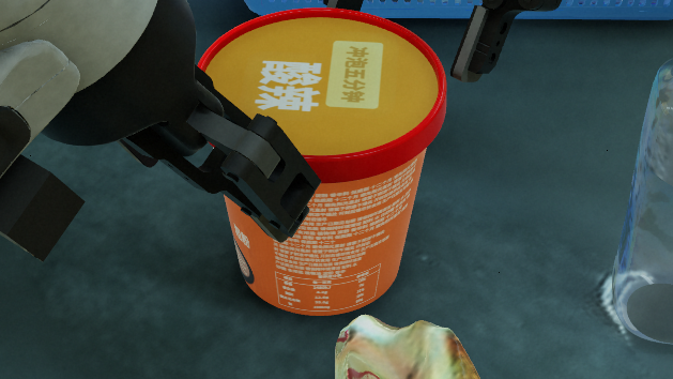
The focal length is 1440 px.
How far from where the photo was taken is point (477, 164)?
804 mm

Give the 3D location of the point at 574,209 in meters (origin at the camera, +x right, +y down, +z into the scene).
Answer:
(0.128, 0.011, 0.777)

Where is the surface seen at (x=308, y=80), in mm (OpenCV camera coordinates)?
(-13, -51, 675)

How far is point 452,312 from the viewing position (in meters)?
0.718

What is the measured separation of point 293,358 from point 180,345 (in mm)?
56

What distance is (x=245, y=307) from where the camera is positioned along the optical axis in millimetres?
719

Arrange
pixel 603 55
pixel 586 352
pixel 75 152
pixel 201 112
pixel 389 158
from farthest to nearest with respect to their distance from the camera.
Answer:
pixel 603 55 > pixel 75 152 > pixel 586 352 > pixel 389 158 > pixel 201 112

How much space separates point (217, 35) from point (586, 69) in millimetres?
228

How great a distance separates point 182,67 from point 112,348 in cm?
22.2

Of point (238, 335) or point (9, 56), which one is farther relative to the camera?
point (238, 335)

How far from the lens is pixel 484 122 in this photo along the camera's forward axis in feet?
2.731

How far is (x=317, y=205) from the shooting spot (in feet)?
2.142

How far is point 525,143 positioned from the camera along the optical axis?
32.20 inches

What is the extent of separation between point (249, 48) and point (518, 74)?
0.231 meters

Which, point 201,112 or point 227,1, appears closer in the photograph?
point 201,112

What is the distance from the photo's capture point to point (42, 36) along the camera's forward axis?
44.9 centimetres

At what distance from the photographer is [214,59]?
2.254ft

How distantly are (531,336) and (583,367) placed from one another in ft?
0.100

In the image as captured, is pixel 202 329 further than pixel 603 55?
No

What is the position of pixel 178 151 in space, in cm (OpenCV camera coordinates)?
(-6.2, -1.5, 56.3)

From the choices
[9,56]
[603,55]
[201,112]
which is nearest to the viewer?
[9,56]

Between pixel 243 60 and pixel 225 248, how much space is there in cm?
11.4

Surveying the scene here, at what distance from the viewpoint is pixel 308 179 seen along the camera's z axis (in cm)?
56.4
